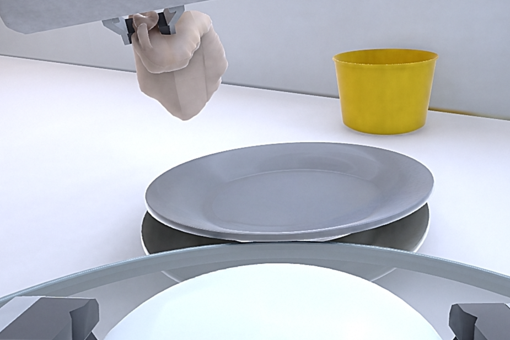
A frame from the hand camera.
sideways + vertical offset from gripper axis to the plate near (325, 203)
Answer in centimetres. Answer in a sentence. Move the gripper 3.4cm right and 3.8cm down.
